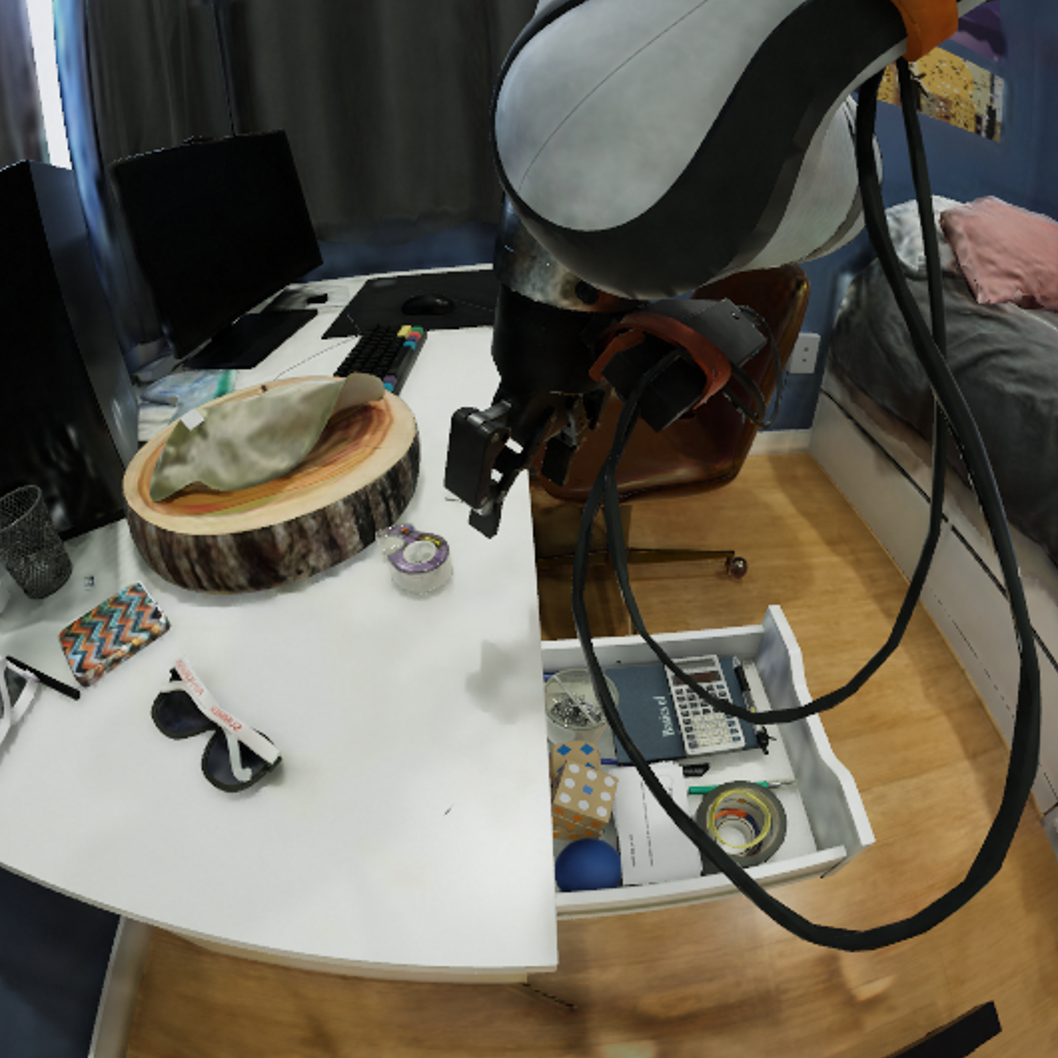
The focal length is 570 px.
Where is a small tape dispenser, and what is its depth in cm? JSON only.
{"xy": [418, 543], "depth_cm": 50.1}
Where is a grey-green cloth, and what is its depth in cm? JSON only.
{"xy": [294, 424], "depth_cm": 52.6}
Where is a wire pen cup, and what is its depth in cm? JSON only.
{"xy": [58, 569], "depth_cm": 50.1}
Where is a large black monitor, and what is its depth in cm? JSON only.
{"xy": [184, 228], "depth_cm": 79.4}
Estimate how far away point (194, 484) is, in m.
0.51
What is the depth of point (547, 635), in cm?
139.0
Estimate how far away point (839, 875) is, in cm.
80.3
